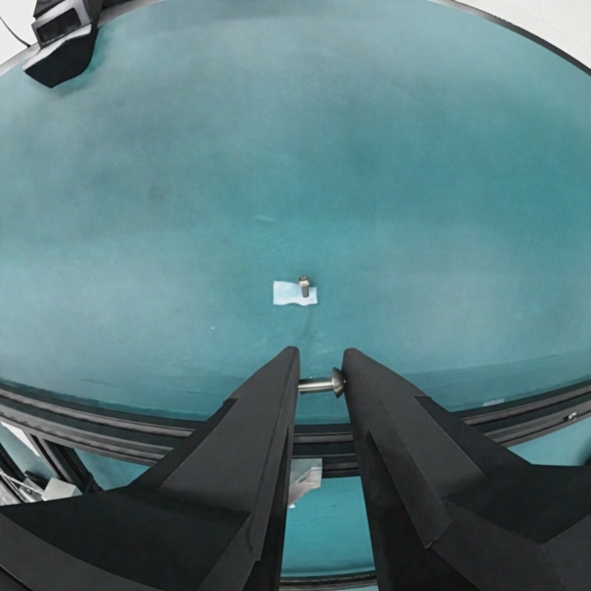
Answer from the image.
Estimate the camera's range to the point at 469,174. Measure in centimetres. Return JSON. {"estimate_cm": 10}
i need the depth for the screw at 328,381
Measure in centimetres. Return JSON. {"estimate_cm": 8}
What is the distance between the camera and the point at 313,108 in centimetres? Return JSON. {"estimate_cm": 10}
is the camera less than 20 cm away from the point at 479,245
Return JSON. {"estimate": true}
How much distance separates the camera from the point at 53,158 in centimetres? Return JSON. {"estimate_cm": 10}
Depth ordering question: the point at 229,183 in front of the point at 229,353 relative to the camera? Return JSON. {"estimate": true}
